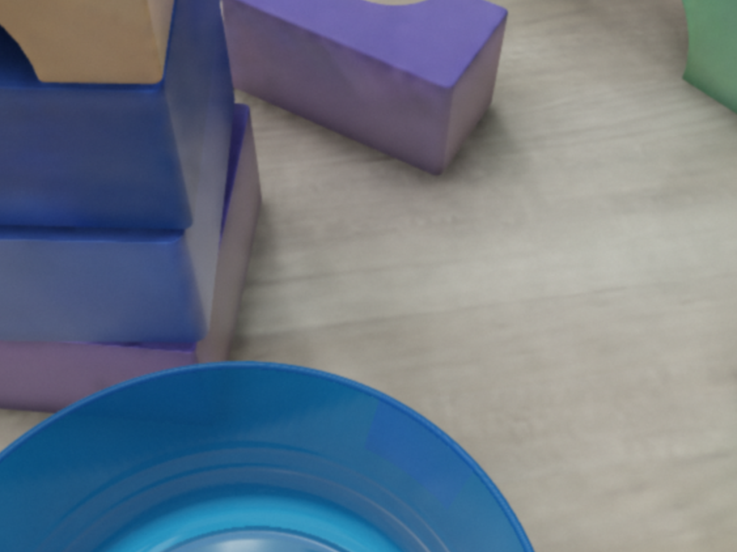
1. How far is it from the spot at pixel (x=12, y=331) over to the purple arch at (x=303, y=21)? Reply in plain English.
approx 0.120 m
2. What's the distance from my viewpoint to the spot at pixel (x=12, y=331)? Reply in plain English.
Around 0.211 m.
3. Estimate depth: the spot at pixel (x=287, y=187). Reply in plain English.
Depth: 0.290 m.
